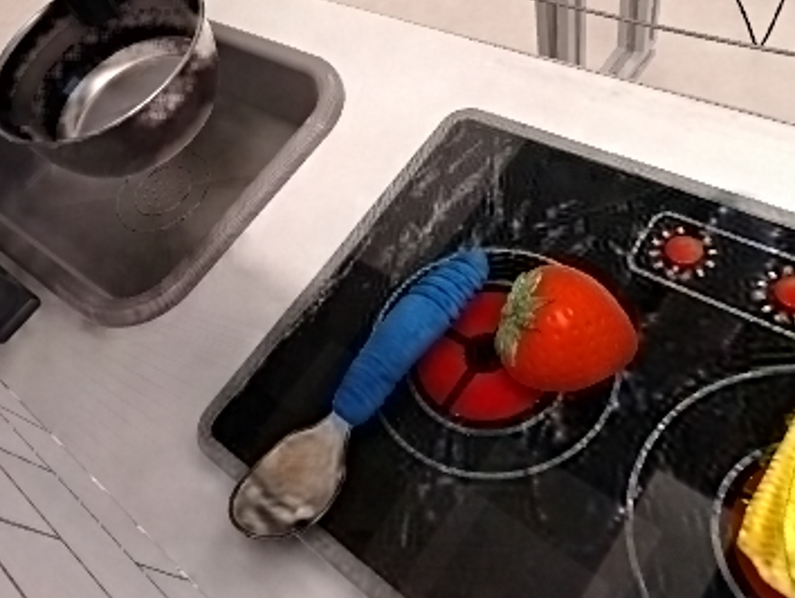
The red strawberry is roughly 1.6 inches across.
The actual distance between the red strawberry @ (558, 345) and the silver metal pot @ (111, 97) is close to 11.3 inches.
